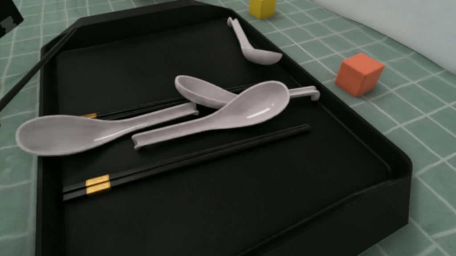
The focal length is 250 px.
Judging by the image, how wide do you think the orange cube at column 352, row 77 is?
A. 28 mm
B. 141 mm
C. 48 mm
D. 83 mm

C

